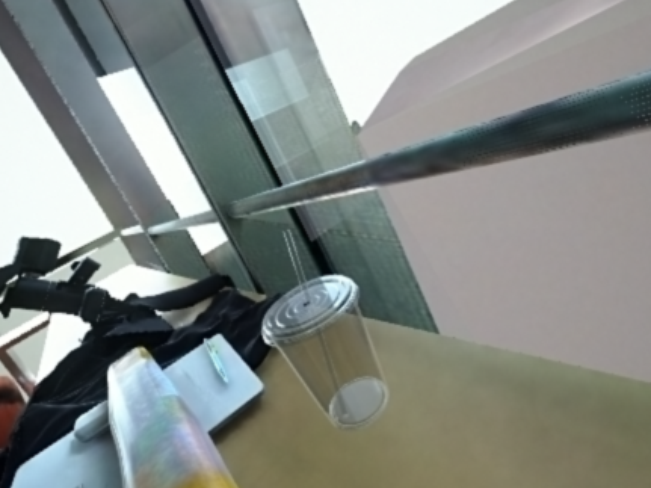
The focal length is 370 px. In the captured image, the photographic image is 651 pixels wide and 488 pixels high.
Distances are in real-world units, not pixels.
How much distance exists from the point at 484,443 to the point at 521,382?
62 mm

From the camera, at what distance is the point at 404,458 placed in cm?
29.9

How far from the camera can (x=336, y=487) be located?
0.30 meters

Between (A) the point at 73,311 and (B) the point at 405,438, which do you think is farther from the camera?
(A) the point at 73,311

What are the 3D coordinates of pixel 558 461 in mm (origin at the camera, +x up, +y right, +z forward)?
(-137, 146, 251)

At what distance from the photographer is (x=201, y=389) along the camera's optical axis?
0.48 metres

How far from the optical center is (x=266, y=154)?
90.4cm

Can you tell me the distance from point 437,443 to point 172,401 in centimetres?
24.3

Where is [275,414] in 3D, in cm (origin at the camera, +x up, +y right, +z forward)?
(-18.3, -5.5, 40.9)

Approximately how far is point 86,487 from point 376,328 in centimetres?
36.0

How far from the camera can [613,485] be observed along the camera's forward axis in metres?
0.23

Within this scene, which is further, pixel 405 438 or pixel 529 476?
pixel 405 438

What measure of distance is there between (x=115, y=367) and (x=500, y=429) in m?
0.47

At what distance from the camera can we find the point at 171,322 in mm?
856

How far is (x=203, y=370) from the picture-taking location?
516 millimetres

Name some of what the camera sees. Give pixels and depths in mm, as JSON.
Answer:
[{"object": "small white case", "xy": [82, 431], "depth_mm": 464}, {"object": "clear plastic container", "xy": [286, 319], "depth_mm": 325}, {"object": "long wrapped package", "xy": [188, 469], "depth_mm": 270}, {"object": "clear plastic cup", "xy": [360, 381], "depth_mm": 324}]

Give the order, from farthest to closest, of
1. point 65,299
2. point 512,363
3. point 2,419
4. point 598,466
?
1. point 2,419
2. point 65,299
3. point 512,363
4. point 598,466

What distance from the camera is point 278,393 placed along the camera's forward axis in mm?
440
